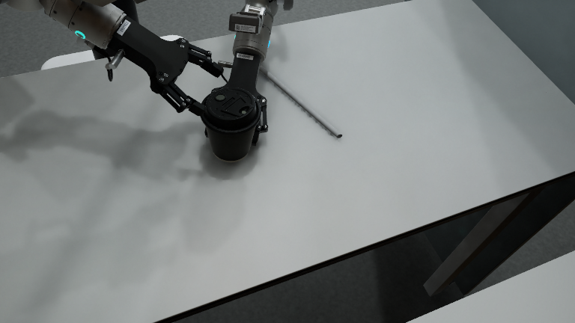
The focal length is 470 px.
For the spot at [261, 292] and the spot at [95, 117], which is farther from the camera?
Answer:
The spot at [261, 292].
For the spot at [294, 150] and the spot at [143, 277], which is farther from the camera?
Answer:
The spot at [294, 150].
How much more remote from the camera is the spot at [404, 278] than the black cup lid at [238, 101]? No need to be exact.
Answer:
31 inches.
Order the spot at [401, 31] and the spot at [305, 4] by distance to the camera: which is closest?
Answer:
The spot at [401, 31].
